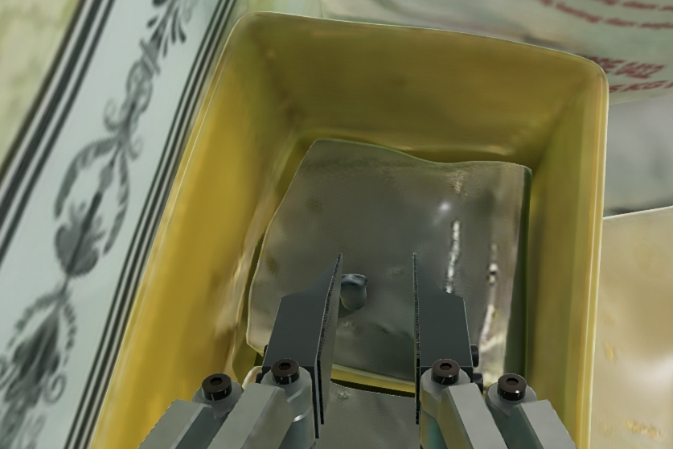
The gripper needs to line up with the small dark cylinder; what side-to-side move does that take?
Left 0.014 m.
The gripper needs to line up with the spot at (254,166); what side-to-side move does that take?
Left 0.060 m.
The gripper needs to line up with the spot at (149,291); what side-to-side move does that take?
Left 0.082 m.
Along the tool's pointing axis, how far past the tip is the small dark cylinder?
Roughly 0.060 m.
Forward distance along the tool axis, fingertips to the spot at (254,166)?
Roughly 0.118 m.
How far forward along the tool axis does the spot at (149,291) sit relative to the gripper's fingertips?
Roughly 0.034 m.
